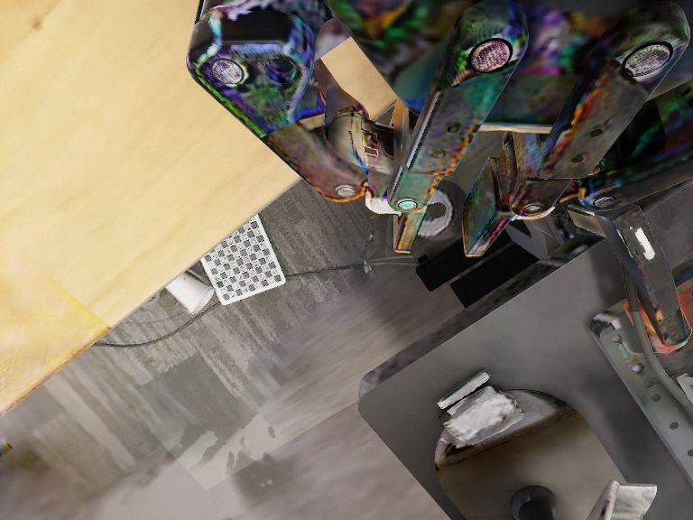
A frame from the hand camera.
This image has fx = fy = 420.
| more distant of pixel column 4, row 253 / pixel column 242, row 95 | pixel column 4, row 253 |
| range to pixel column 245, row 40 | 7.3 cm |
| depth at pixel column 595, row 163 | 9.4 cm |
| distance from camera to pixel column 539, row 496 | 29.8 cm |
| pixel column 186, row 171–pixel column 4, row 253 distance | 12.6 cm |
| pixel column 530, row 60 depth from viewpoint | 7.7 cm |
| pixel column 186, row 171 distance from lens | 23.5 cm |
